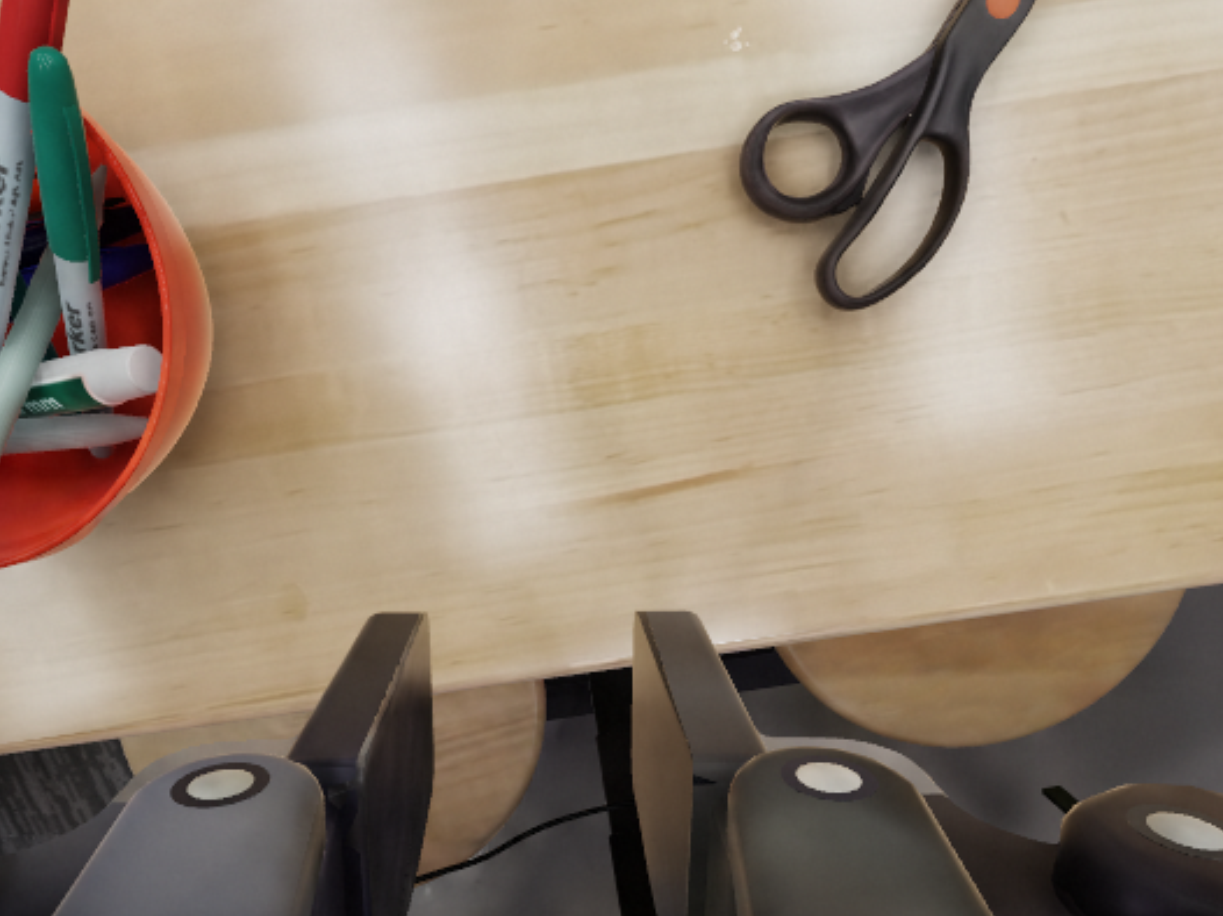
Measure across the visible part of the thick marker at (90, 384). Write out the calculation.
Real span ~ 1.6 cm
Edges: (85, 353), (94, 409)
Apparent span = sqrt((94 - 85)**2 + (409 - 353)**2) = 57 px
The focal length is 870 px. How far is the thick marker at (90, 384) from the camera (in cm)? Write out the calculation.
Distance = focal length * real span / apparent span = 870 * 1.6 / 57 = 24.4 cm
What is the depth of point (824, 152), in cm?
29.1
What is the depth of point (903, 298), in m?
0.302
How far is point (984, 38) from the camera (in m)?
0.270
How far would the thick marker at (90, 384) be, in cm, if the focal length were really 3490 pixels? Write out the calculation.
Distance = focal length * real span / apparent span = 3490 * 1.6 / 57 = 98.0 cm
